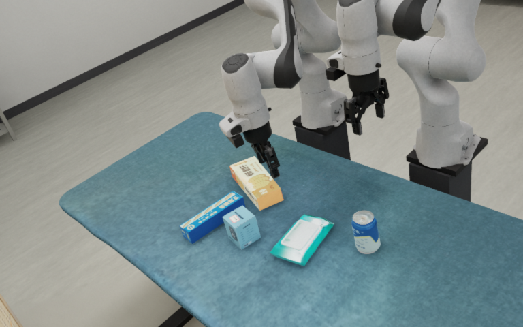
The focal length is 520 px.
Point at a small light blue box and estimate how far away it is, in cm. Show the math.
Location: (238, 227)
Edges: (232, 210), (251, 243)
Size in the image = √((251 − 232)² + (243 − 210)²) = 38 px
Real size ≈ 10.7 cm
Depth = focal length × real size ÷ size in the image = 520 × 10.7 ÷ 38 = 146.4 cm
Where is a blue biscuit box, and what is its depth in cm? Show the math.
Location: (194, 229)
Edges: (183, 236), (242, 196)
Size in the image = √((242 − 183)² + (236 − 196)²) = 71 px
Real size ≈ 21.7 cm
Depth = focal length × real size ÷ size in the image = 520 × 21.7 ÷ 71 = 158.9 cm
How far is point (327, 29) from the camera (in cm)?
171.5
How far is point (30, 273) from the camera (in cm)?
276.3
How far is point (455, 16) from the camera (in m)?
1.407
